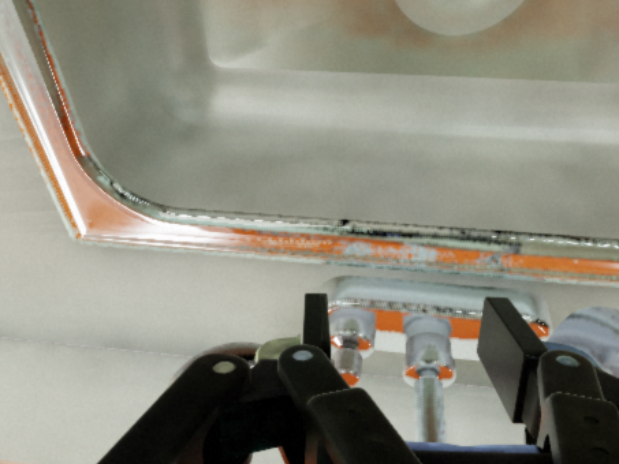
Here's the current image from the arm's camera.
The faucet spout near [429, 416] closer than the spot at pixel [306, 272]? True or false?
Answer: True
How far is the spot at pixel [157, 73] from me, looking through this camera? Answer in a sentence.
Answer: I'd say 37.0 cm.
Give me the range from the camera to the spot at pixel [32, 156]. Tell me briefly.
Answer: Somewhere near 30.8 cm.
